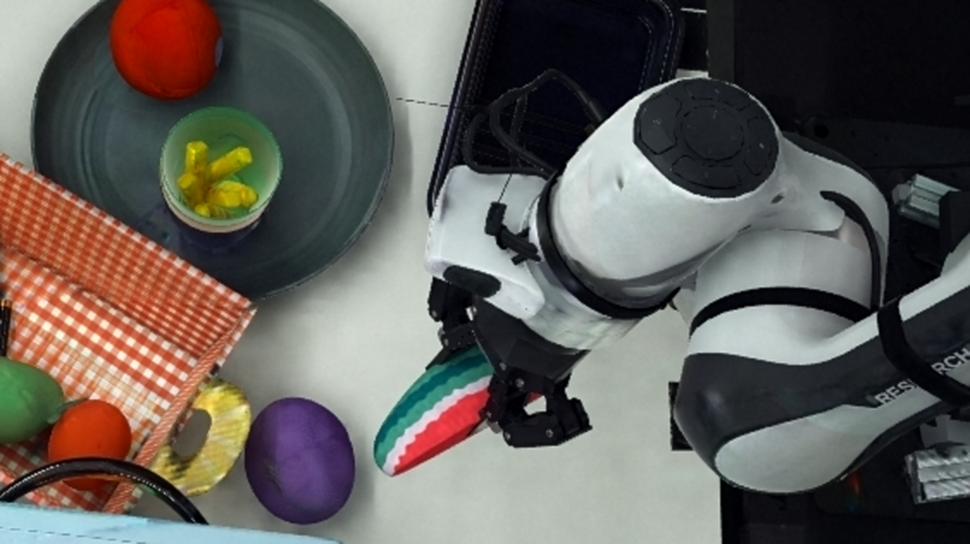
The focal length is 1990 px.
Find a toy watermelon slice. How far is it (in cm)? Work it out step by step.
Pixel: (464, 393)
Opposite edges: (415, 382), (452, 447)
Size in the image = sqrt((452 - 415)^2 + (447 - 382)^2) = 75 px
True size: about 4.9 cm
Depth = focal length * true size / size in the image = 1990 * 4.9 / 75 = 130.0 cm
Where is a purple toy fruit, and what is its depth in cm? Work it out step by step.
Pixel: (316, 446)
Opposite edges: (299, 398), (299, 525)
Size in the image = 525 - 398 = 127 px
True size: about 8.3 cm
Depth = focal length * true size / size in the image = 1990 * 8.3 / 127 = 130.1 cm
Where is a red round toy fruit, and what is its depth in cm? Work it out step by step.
Pixel: (169, 49)
Opposite edges: (110, 41), (221, 41)
Size in the image = 221 - 110 = 111 px
True size: about 7.6 cm
Depth = focal length * true size / size in the image = 1990 * 7.6 / 111 = 136.3 cm
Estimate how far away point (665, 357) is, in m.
1.417
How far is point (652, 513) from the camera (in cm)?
138.0
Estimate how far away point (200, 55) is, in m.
1.367
